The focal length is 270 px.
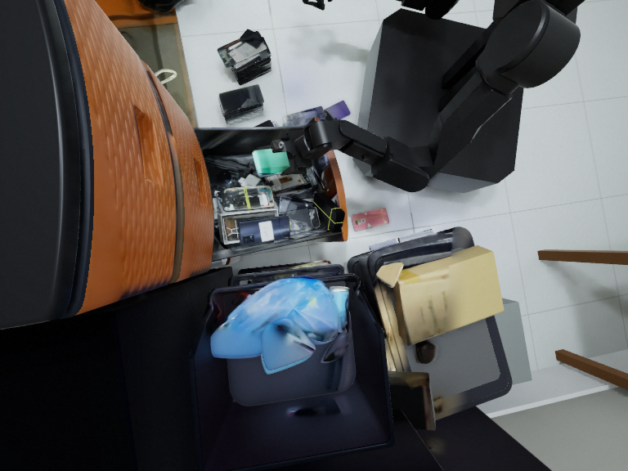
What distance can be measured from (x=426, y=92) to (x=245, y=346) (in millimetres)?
1080

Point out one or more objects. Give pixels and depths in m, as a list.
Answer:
- cardboard box [439,281]: 0.652 m
- blue bag [239,335]: 0.607 m

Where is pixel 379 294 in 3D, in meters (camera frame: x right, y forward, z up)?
(0.171, 0.712, -0.154)

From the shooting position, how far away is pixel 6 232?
23.3 centimetres

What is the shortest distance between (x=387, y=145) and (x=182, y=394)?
76.8cm

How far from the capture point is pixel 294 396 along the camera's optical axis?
668 mm

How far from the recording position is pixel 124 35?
1174mm

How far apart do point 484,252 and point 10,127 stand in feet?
2.708

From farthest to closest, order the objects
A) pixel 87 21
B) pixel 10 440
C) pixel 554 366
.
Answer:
pixel 554 366 → pixel 10 440 → pixel 87 21

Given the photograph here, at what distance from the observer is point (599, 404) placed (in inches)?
41.85

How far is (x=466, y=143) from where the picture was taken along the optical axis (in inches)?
27.80

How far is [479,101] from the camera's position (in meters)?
0.612

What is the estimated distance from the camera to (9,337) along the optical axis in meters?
0.363

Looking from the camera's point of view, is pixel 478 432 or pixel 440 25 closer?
pixel 478 432

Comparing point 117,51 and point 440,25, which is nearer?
point 117,51

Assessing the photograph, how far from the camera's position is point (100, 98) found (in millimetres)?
302

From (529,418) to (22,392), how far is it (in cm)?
147.5

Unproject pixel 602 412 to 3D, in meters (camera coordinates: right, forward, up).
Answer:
(1.073, 1.021, -0.659)
